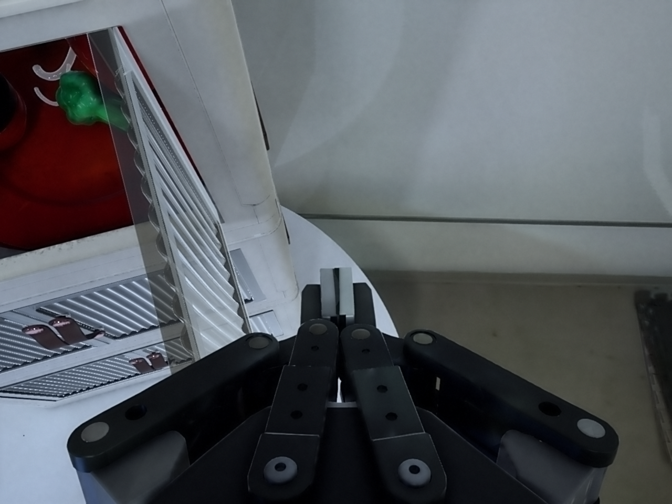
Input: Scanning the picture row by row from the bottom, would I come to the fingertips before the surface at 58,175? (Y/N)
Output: Y.
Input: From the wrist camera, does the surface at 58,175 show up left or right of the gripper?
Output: Left!
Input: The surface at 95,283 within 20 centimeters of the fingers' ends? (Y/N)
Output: N
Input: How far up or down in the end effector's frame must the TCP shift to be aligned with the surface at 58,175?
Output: You'd move 3.1 centimeters down.
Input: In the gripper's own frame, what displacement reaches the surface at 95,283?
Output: Move 19.8 centimeters to the left, 10.9 centimeters down and 19.7 centimeters forward.
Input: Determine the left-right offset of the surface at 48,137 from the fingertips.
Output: 24.6 centimeters to the left, approximately.
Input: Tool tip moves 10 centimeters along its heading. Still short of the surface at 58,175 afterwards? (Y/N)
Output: Y
